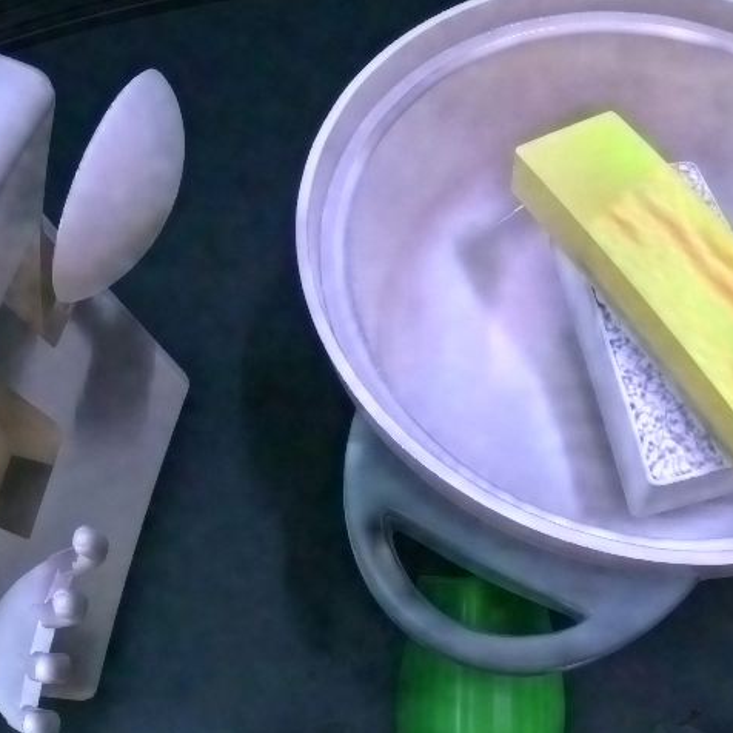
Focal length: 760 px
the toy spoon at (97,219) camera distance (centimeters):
7.8
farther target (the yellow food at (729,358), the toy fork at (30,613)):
yellow food
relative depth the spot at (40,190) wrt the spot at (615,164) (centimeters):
-4.0
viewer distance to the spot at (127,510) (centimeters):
14.8
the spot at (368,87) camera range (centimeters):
12.9
